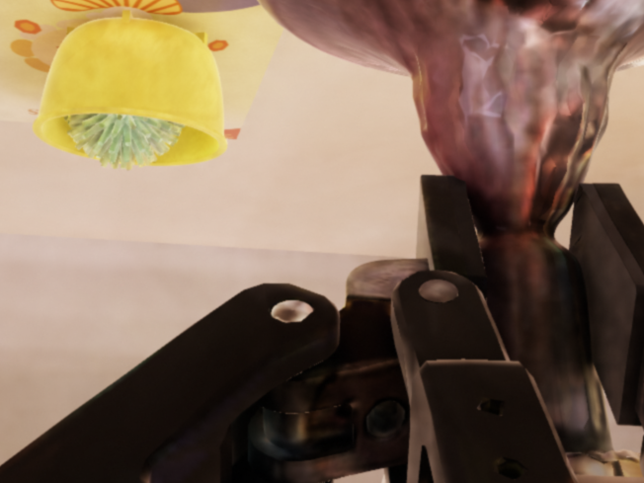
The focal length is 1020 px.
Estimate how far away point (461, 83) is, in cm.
16.4
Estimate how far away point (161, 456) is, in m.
0.097
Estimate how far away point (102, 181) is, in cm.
51.5
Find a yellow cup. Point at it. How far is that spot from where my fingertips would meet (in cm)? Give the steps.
Where the fingertips would meet: pixel (514, 232), depth ≈ 17.4 cm
Yellow cup: pixel (88, 81), depth ≈ 30.0 cm
Forward = object depth − fingertip depth = 30.0 − 17.4 = 12.6 cm
Right of the fingertips ≈ -10.6 cm
Down from the fingertips ≈ -2.7 cm
Distance = √(forward² + right² + down²) = √(12.6² + (-10.6)² + (-2.7)²) = 16.7 cm
